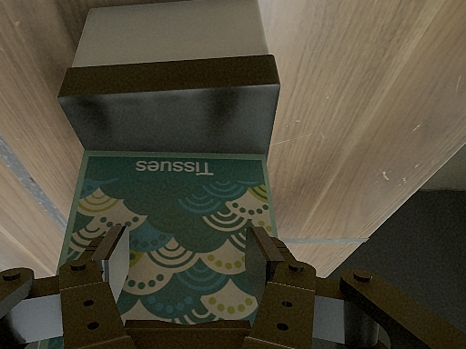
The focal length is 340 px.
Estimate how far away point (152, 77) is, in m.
0.17
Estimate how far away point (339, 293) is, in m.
0.10
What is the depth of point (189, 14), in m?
0.21
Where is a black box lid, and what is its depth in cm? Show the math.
Pixel: (230, 114)
Edge pixels: (58, 95), (276, 108)
Size in the image = sqrt((276 - 58)^2 + (108 - 95)^2) = 218 px
Actual size ≈ 11.2 cm
Depth = focal length * actual size / size in the image = 340 * 11.2 / 218 = 17.5 cm
